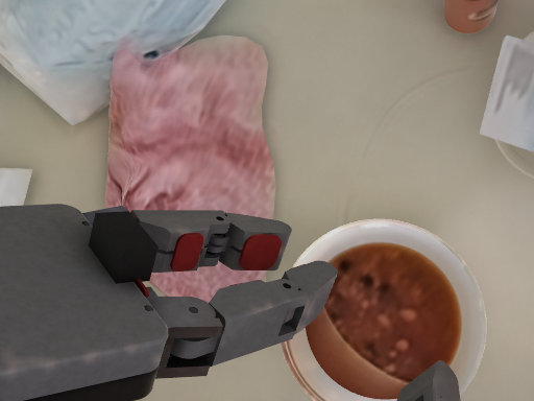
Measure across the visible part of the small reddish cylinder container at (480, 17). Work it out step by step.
Actual size ≈ 3.9 cm
Edges: (444, 17), (493, 17)
Size in the image = 493 − 444 = 49 px
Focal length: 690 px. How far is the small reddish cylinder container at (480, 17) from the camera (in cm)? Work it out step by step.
Depth = focal length × actual size ÷ size in the image = 690 × 3.9 ÷ 49 = 54.9 cm
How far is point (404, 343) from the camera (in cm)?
52.2
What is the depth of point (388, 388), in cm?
52.0
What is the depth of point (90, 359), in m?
0.34
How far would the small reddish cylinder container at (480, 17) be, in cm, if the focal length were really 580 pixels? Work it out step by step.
Depth = focal length × actual size ÷ size in the image = 580 × 3.9 ÷ 49 = 46.2 cm
